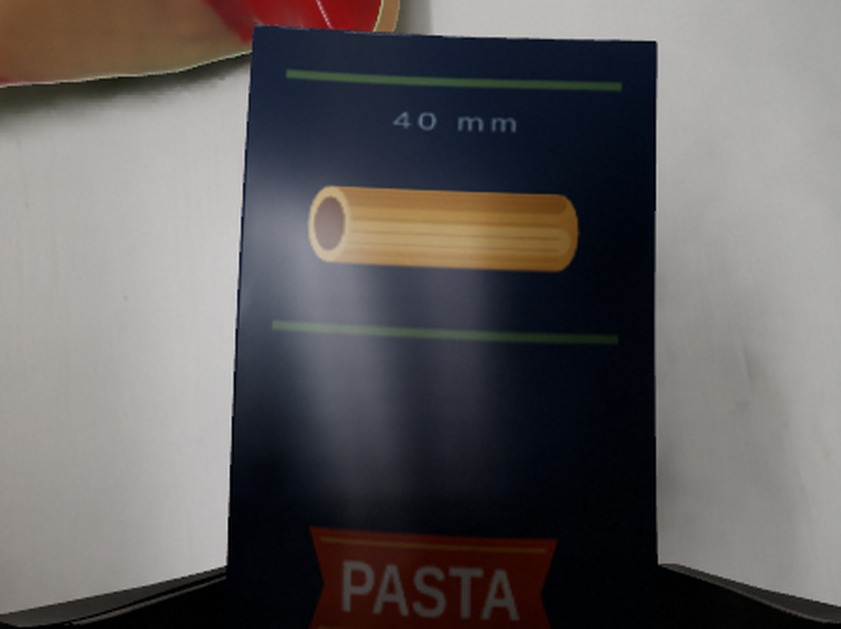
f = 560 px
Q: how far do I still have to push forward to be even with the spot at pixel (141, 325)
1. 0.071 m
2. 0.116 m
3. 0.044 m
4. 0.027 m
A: 2.
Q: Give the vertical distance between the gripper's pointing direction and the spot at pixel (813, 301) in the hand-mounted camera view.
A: 0.005 m up.
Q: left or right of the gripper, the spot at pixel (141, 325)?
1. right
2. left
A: 2.
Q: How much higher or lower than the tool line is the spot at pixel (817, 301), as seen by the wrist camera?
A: 0.005 m up.
